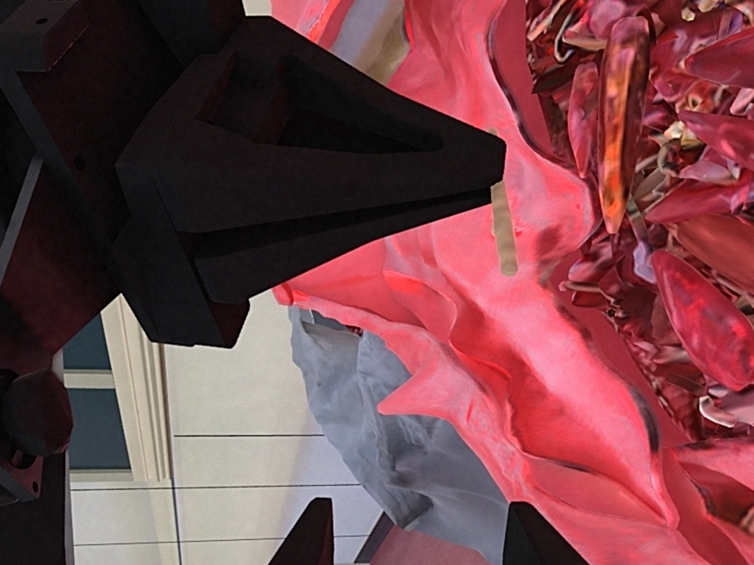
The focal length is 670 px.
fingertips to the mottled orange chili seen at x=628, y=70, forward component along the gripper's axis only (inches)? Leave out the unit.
8.7
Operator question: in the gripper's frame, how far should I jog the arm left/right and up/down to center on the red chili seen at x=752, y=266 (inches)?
right by 5.1; down by 0.7
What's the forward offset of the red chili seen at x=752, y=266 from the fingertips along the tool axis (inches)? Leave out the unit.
5.9
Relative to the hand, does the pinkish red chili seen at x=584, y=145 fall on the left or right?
right
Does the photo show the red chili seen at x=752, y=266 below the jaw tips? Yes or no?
No.
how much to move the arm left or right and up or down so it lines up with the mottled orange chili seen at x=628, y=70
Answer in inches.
right by 3.8; up by 1.5
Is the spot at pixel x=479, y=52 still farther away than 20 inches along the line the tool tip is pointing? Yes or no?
No.
